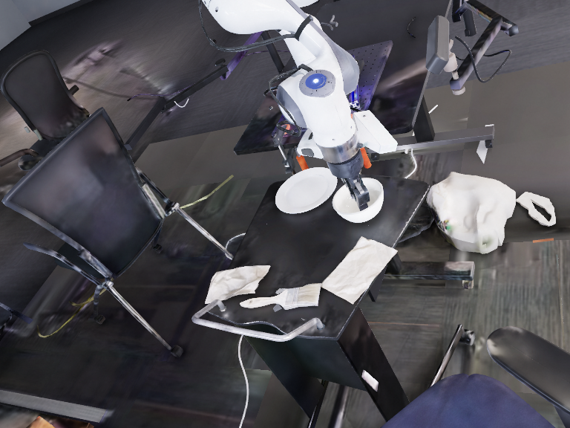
Operator: Measure how far the white plate seen at (314, 188) and the black chair seen at (71, 202) are from each other. (Unit: m) Answer in a sentence.
Robot: That's roughly 1.02 meters.
Operator: How far back from the lens is the paintbrush seen at (308, 297)? (Unit: m) Answer in a sentence.
Robot: It's 1.18 meters away.
Operator: Estimate the distance that separates the wrinkled off-white sheet seen at (357, 274) and the paintbrush seen at (308, 297). (Unit: m) Tell me briefly.
Robot: 0.12 meters
Operator: What depth does the camera see the white plastic bag seen at (458, 203) at? (Unit: m) Tell me briefly.
Robot: Roughly 2.07 meters.
Operator: Which is farther out, the point at (538, 128) or the black chair seen at (71, 202)? Tell me briefly.
Robot: Farther: the point at (538, 128)
